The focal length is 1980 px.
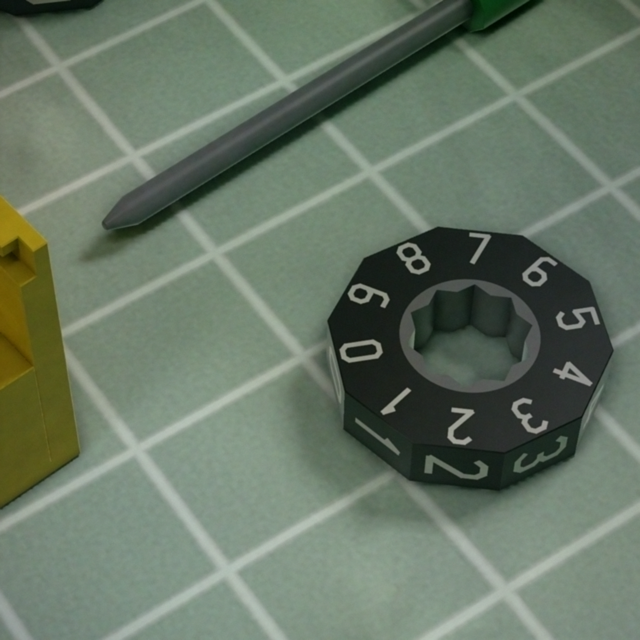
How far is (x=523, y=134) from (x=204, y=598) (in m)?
0.160

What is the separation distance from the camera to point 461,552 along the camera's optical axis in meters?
0.447

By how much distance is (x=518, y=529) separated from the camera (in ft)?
1.480

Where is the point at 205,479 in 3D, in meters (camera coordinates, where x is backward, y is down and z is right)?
(-0.458, 0.037, -0.026)

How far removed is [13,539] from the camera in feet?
1.470

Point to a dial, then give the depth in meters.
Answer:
(558, 340), 0.463 meters

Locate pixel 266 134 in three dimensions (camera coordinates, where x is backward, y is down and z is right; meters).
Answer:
(-0.509, -0.048, -0.014)

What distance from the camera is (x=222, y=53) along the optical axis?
0.541 m

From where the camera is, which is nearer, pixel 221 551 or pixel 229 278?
pixel 221 551

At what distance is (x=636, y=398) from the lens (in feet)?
1.552

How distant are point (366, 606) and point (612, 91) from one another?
171mm

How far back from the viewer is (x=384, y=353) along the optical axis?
46.0 cm

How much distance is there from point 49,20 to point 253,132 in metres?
0.078

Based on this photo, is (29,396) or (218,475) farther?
(218,475)

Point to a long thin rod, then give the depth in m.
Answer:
(477, 13), 0.538 m

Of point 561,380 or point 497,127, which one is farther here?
point 497,127

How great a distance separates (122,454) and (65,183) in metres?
0.085

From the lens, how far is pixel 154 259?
1.631 feet

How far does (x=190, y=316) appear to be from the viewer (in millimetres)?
486
